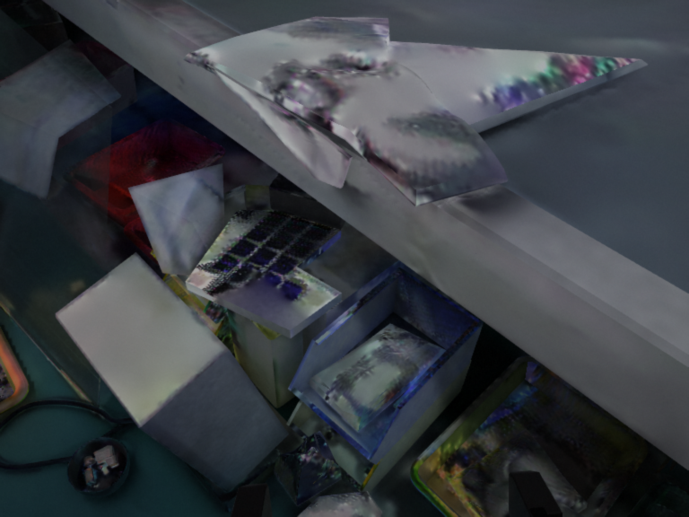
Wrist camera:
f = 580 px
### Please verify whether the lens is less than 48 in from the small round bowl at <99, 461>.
yes

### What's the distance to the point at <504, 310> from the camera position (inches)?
11.5

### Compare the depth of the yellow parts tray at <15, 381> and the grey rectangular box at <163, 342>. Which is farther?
yellow parts tray

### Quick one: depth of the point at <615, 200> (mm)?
296

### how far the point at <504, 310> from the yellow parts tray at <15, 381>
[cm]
61.8

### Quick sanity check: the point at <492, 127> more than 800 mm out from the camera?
no

